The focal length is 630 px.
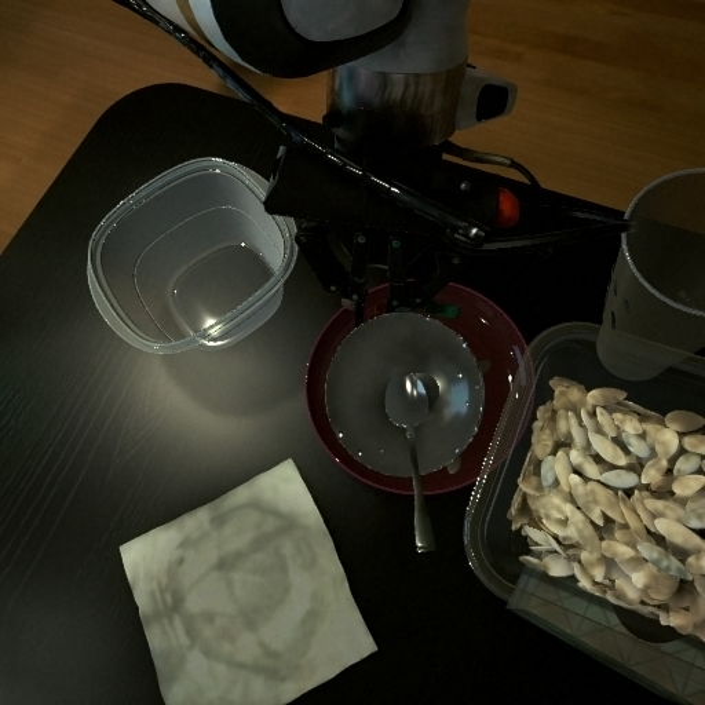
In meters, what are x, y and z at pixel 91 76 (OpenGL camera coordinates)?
(-0.720, 0.762, -1.727)

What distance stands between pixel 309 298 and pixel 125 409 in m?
0.194

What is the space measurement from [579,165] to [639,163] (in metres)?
0.129

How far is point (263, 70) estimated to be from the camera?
0.311 m

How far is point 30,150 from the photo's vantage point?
1656mm

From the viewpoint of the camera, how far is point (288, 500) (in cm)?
51.1

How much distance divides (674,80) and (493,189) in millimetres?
1397

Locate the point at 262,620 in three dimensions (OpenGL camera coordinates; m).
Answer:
(-0.069, -0.205, -0.480)

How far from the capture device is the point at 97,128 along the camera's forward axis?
0.696 m

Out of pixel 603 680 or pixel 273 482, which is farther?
pixel 273 482

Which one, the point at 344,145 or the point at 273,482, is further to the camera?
the point at 273,482

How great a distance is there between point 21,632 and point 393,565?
0.305 meters

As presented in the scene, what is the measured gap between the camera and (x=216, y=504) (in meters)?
0.518

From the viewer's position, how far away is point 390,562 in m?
0.484

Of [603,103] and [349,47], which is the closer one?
[349,47]

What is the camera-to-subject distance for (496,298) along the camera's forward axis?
55.4 cm

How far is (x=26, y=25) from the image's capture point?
1.844m
